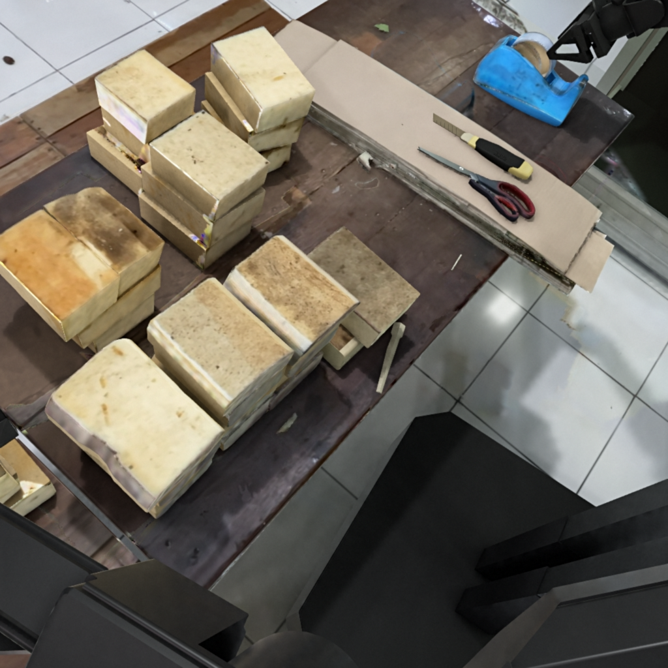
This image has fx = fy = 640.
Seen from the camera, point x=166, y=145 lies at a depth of 84 centimetres.
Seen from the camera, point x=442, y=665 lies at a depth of 123 centimetres.
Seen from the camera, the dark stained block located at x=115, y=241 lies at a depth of 76 centimetres.
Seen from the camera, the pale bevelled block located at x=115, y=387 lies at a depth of 63 centimetres.
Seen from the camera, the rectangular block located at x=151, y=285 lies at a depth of 83 centimetres.
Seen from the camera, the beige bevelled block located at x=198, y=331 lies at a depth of 68 centimetres.
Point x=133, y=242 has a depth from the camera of 77 centimetres.
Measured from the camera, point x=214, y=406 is 68 centimetres away.
